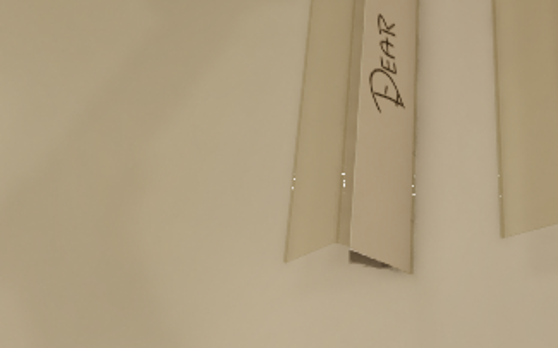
Okay, the dear name plate stand at (344, 86) versus point (19, 28): which one's closer to the camera?
The dear name plate stand at (344, 86).
Report the depth value at point (483, 222). Use metres.
I'd say 0.288 m.
Quick check: how far is the dear name plate stand at (344, 86) from point (227, 335)? Use metres.
They're about 0.139 m apart.
Is distance camera to point (210, 179) smaller than 0.4 m? Yes or no?
Yes
How far into the scene is point (460, 244), counting from the camera? Use metres.
Estimated at 0.285 m.
